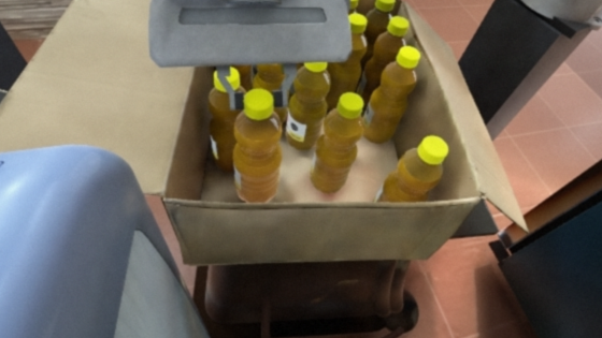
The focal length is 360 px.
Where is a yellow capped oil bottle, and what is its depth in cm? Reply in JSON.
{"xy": [254, 145], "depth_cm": 39.5}
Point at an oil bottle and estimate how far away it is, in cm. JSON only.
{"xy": [391, 107], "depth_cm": 57.9}
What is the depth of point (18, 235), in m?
0.148
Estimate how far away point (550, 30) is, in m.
0.632
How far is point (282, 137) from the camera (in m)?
0.639
